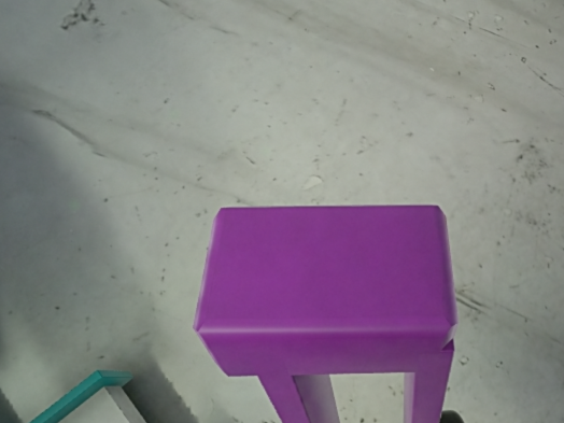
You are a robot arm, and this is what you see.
Q: What's the camera depth reading for the tweezers at column 277, row 277? In mm, please. Answer in JSON.
A: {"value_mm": 45}
Q: Between point column 505, row 266 and point column 94, row 108, which is at greater depth? Answer in JSON.
A: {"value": "point column 94, row 108"}
Q: Between point column 531, row 381 and point column 61, row 235, which is at greater depth? Answer in JSON.
A: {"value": "point column 61, row 235"}
